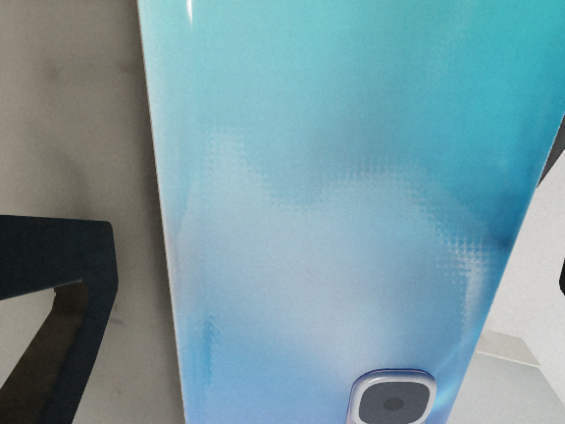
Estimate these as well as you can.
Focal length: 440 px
Please determine how far apart the spot at pixel column 343, row 143 and the spot at pixel column 50, row 68 are. Measure in mm. Digits only.
55
If I'm looking through this camera, how far away is the spot at pixel column 50, row 68, in mm? Digits only.
78
I want to know how far the spot at pixel column 527, row 171 is from the spot at pixel column 387, row 90. Measure in mm. Digits only.
32
Is distance camera to the spot at pixel column 343, row 143 smaller than 36 mm?
No.
what depth is the spot at pixel column 147, row 12 at
Measure in mm. Digits only.
66
Please report the distance between the lens and the spot at pixel column 129, row 391. Measure in mm. Digits only.
123
